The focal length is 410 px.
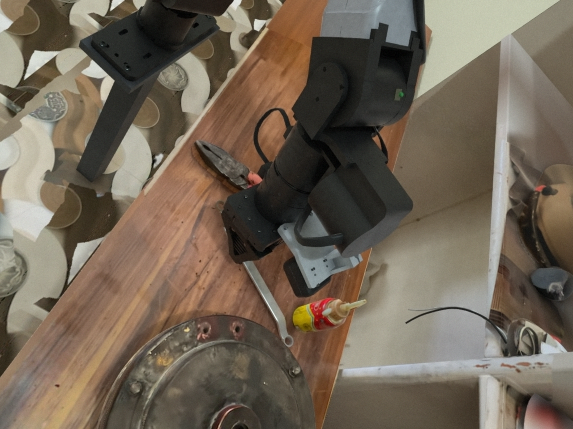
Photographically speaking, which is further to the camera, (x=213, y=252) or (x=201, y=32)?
(x=201, y=32)

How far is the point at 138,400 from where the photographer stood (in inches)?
13.61

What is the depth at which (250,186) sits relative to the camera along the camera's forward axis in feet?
1.835

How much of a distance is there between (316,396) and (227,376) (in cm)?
19.0

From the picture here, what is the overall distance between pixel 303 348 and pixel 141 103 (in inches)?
19.32

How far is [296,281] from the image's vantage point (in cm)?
41.8

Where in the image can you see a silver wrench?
[279,317]

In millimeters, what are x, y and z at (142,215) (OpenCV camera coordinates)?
(-166, 1, 476)

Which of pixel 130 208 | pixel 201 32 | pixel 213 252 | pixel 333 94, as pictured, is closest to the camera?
pixel 333 94

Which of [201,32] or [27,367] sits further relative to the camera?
[201,32]

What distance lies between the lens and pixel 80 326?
1.319 ft

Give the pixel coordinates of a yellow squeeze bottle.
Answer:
[313, 313]

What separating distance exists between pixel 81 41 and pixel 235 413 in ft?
1.516

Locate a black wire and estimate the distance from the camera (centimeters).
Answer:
(487,319), 40.5 centimeters

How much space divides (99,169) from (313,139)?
0.687 metres

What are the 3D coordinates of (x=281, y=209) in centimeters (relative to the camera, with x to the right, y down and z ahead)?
(-0.5, -0.5, 40.5)

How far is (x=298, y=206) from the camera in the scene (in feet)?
1.314

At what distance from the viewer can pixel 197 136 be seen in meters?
0.558

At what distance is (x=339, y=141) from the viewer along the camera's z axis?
33.2 cm

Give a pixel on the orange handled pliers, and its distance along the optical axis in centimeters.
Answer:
[229, 171], 55.2 centimeters

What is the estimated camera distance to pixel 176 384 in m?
0.356
